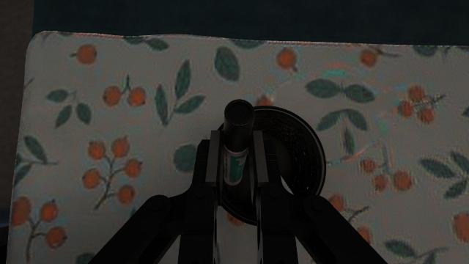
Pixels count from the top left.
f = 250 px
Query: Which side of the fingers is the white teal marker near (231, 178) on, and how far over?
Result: Left 0.3 centimeters.
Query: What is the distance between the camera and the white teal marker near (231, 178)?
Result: 21.1 centimeters.
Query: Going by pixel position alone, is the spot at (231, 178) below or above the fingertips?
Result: Below.
